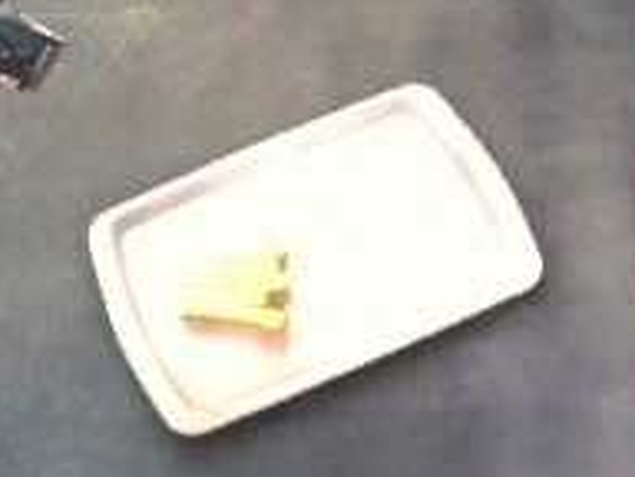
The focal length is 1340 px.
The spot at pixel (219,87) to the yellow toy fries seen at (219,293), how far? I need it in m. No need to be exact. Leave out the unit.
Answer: 0.15
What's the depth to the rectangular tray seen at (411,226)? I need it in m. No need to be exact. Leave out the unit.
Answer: 0.73
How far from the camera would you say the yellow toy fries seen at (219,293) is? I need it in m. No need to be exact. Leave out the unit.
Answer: 0.71
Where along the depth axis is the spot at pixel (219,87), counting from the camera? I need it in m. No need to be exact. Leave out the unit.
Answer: 0.80
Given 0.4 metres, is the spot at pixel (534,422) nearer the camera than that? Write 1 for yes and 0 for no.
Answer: 0
